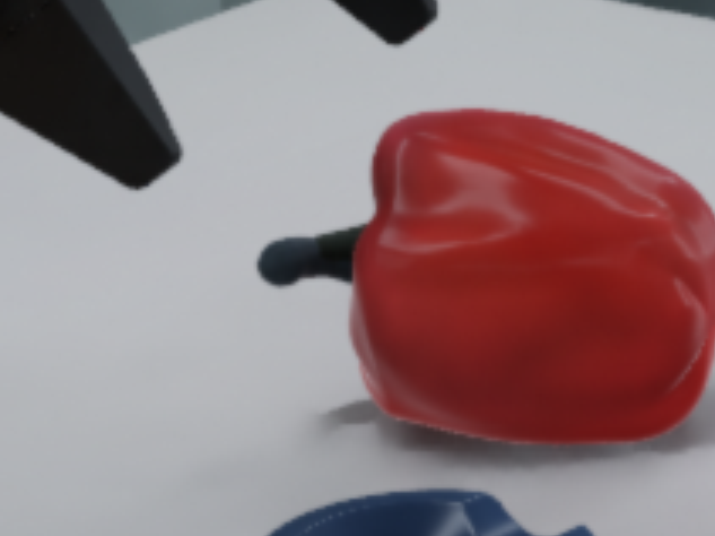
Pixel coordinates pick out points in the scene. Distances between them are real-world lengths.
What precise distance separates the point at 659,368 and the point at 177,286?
15.9cm

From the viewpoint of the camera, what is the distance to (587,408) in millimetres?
1026

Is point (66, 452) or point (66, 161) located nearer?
point (66, 452)

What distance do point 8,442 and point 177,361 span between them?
0.191 feet

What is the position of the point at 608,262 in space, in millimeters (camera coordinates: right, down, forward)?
(53, -1, 1019)

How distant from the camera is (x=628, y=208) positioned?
40.35 inches

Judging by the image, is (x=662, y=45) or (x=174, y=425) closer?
(x=174, y=425)

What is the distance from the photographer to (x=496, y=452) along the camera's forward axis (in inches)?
40.74

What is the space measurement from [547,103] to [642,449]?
24.6 cm

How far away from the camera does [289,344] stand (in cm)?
110.3

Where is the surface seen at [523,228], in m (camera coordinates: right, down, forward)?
(0.035, -0.008, 1.021)

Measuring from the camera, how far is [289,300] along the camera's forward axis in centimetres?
113.1

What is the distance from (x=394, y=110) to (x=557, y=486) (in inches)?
10.50

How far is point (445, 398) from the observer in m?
1.03

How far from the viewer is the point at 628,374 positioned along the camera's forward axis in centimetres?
102.5

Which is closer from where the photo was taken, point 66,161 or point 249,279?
point 249,279

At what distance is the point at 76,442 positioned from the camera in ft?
3.45

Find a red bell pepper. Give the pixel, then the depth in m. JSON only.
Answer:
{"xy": [465, 266], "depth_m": 1.017}
